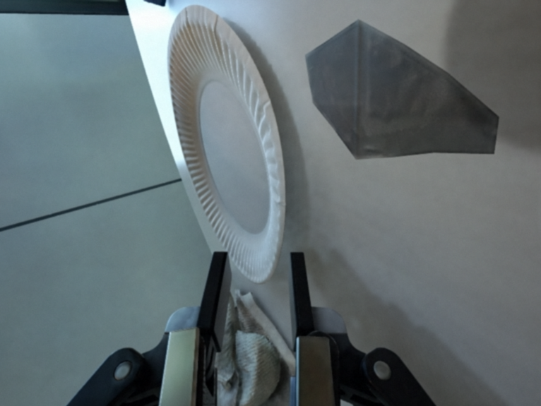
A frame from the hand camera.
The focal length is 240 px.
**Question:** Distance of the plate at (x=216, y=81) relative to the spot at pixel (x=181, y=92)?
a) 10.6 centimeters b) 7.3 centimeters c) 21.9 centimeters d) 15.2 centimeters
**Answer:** b)

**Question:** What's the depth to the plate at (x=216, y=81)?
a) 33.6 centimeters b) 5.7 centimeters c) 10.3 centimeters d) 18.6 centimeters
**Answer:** d)

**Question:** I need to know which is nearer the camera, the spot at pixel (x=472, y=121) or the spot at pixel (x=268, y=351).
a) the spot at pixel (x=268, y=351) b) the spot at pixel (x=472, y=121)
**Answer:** b)

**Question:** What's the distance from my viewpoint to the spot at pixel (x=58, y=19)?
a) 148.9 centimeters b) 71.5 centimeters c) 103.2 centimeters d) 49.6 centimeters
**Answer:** c)

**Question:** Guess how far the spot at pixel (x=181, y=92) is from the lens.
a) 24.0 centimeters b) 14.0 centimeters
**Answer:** a)

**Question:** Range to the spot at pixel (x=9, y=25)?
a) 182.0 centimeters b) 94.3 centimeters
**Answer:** b)

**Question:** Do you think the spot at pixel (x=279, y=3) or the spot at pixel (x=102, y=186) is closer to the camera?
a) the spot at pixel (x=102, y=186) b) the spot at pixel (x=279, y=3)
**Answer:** b)

